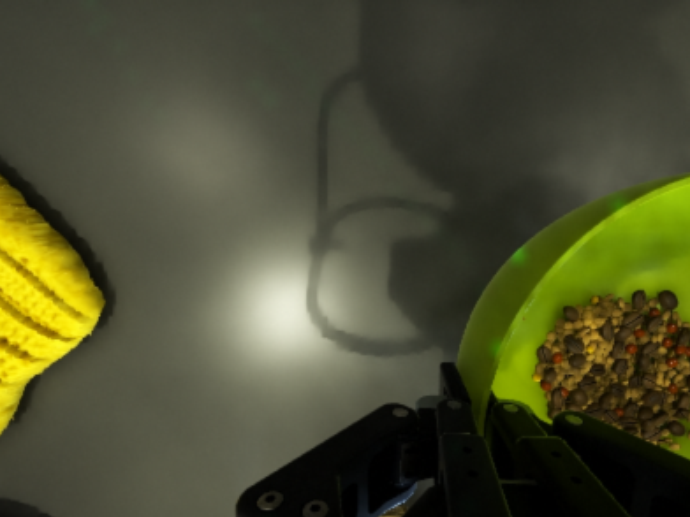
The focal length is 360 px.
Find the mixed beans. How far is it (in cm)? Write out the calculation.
Pixel: (601, 373)
Edge pixels: (588, 394), (611, 369)
Size in pixels = √((611 - 588)² + (394 - 369)²) = 34 px
Real size ≈ 2.1 cm
Distance = focal length × real size / size in pixels = 360 × 2.1 / 34 = 22.2 cm
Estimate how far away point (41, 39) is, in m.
0.222
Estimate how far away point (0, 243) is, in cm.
21.1
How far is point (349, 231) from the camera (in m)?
0.248
